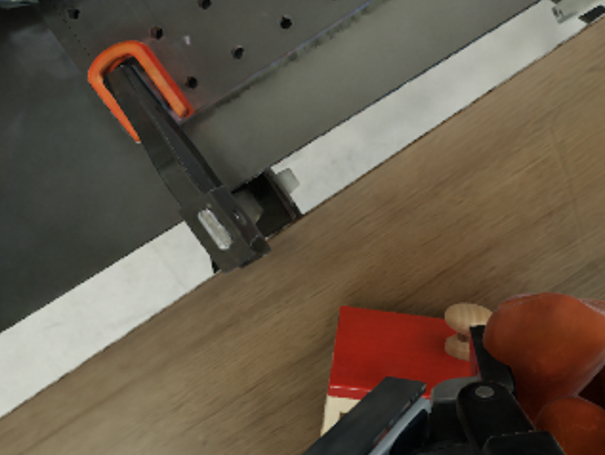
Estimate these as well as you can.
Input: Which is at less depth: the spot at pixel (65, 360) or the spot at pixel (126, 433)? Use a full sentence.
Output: From the camera's viewpoint, the closer of the spot at pixel (65, 360) and the spot at pixel (126, 433) is the spot at pixel (126, 433).
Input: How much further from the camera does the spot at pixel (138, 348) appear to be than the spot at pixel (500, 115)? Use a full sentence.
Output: Relative to the spot at pixel (500, 115), the spot at pixel (138, 348) is further back by 0.05 m.
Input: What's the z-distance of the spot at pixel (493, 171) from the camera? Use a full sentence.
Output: The scene depth at the spot at pixel (493, 171) is 0.28 m.
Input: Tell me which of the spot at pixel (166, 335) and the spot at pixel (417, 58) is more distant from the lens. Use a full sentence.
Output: Of the pair the spot at pixel (166, 335) and the spot at pixel (417, 58), the one farther out is the spot at pixel (166, 335).
